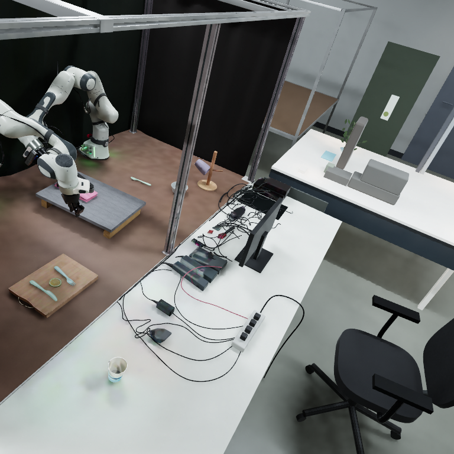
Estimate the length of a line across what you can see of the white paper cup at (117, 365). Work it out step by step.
Real span ≈ 9.2 cm
Opposite edges: (117, 357), (117, 381)
Apparent span = 381 - 357 = 24 px
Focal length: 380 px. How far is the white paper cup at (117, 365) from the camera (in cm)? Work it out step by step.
Depth = focal length * real span / apparent span = 380 * 9.2 / 24 = 145.7 cm
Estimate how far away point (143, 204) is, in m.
2.33
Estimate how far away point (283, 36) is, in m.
2.47
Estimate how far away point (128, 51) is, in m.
2.88
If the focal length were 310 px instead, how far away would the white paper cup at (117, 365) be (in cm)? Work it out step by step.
Depth = focal length * real span / apparent span = 310 * 9.2 / 24 = 118.8 cm
